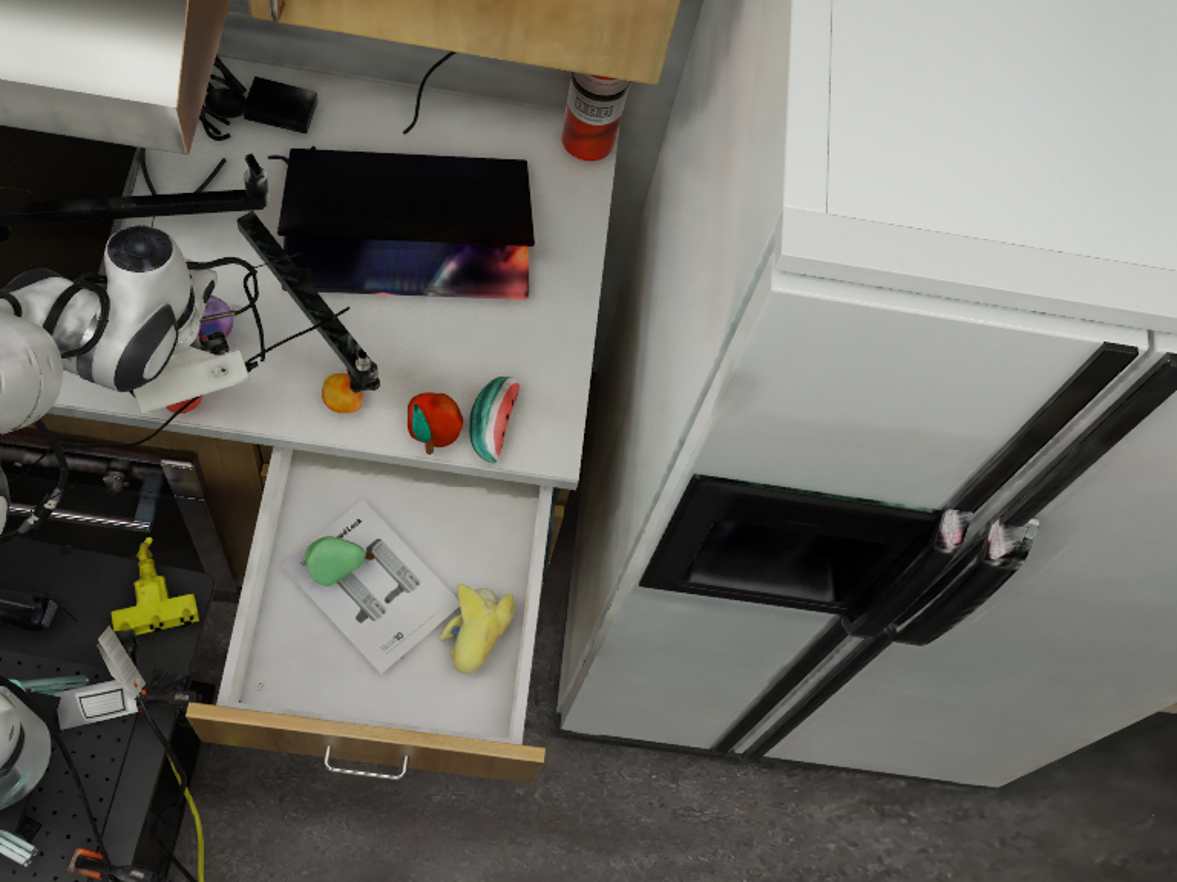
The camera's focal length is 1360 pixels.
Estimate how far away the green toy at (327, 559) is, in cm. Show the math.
Actual size ≈ 7.3 cm
Endpoints: (309, 572), (353, 543)
Size in pixels = √((353 − 309)² + (572 − 543)²) = 53 px
Depth = focal length × actual size / size in pixels = 1360 × 7.3 / 53 = 187.3 cm
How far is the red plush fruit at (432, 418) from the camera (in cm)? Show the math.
Actual size ≈ 7.9 cm
Endpoints: (419, 393), (447, 445)
Size in pixels = √((447 − 419)² + (445 − 393)²) = 59 px
Depth = focal length × actual size / size in pixels = 1360 × 7.9 / 59 = 182.1 cm
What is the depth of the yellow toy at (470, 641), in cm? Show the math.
Actual size ≈ 12.4 cm
Endpoints: (460, 672), (489, 589)
Size in pixels = √((489 − 460)² + (672 − 589)²) = 88 px
Depth = focal length × actual size / size in pixels = 1360 × 12.4 / 88 = 191.6 cm
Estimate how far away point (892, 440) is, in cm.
130.1
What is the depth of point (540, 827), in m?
2.520
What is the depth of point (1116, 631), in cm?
171.5
